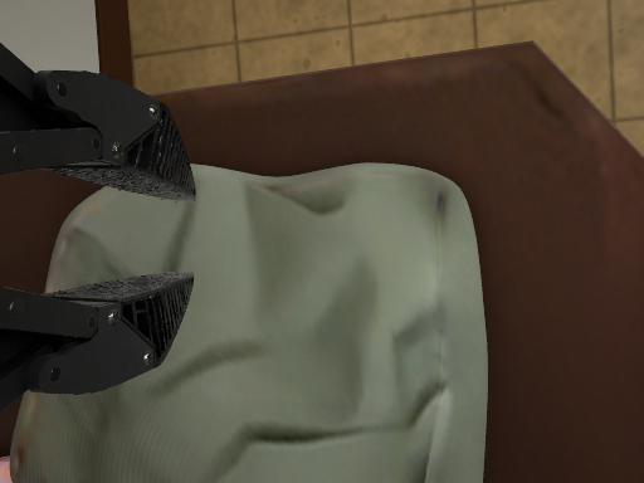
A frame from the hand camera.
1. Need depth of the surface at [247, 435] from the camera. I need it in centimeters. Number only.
22.4
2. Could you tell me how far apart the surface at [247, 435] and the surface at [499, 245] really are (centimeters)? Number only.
17.6
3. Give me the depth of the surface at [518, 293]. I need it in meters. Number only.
0.268
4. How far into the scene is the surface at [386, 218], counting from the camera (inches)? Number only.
9.8
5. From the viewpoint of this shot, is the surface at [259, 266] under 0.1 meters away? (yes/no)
no
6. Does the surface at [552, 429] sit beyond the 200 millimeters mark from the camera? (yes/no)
yes
